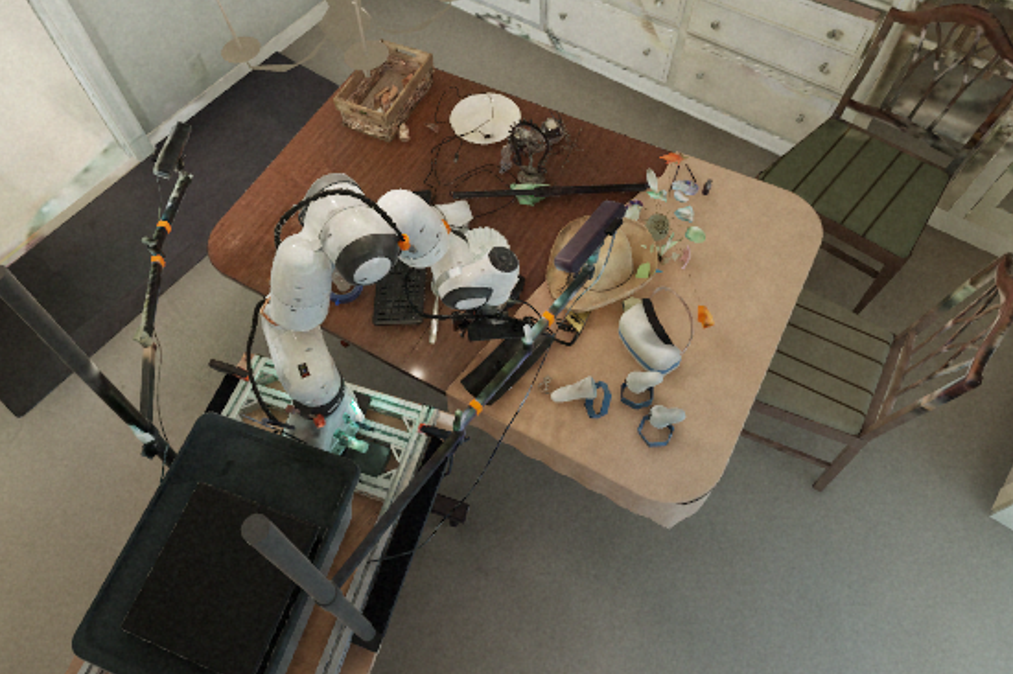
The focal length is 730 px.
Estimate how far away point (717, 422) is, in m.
1.734
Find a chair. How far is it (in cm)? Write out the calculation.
Position in the image: (896, 181)
Edges: (841, 97), (948, 182)
Span in pixels = √((948 − 841)² + (182 − 97)²) = 137 px
Physical span ≈ 44.8 cm
Distance from the camera = focal length × physical span / span in pixels = 730 × 44.8 / 137 = 238.7 cm
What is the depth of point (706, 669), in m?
2.135
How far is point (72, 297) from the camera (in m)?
3.046
